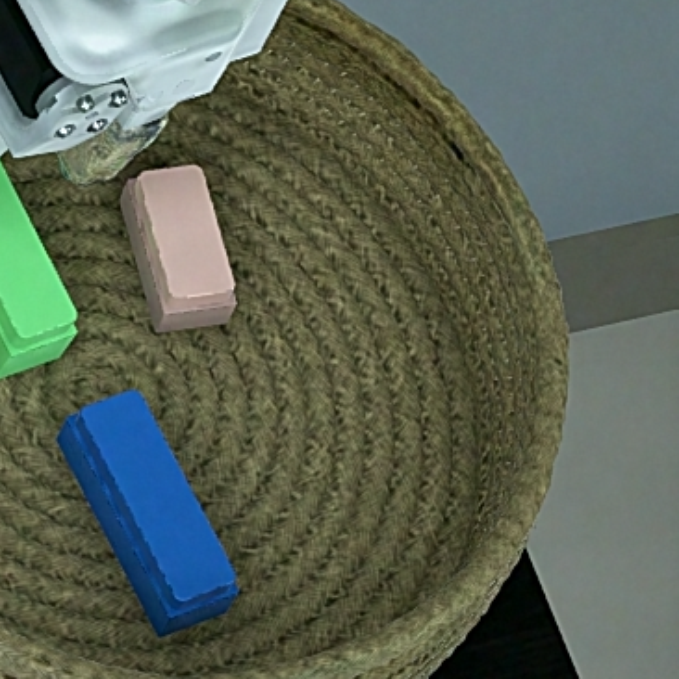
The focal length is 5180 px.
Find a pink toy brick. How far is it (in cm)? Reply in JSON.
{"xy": [184, 242], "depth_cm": 126.6}
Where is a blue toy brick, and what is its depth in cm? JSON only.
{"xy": [121, 499], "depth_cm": 122.7}
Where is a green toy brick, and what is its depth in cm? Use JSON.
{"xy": [28, 333], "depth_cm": 123.7}
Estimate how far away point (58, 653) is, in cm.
117.1
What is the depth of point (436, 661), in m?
1.22
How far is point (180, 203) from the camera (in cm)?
127.1
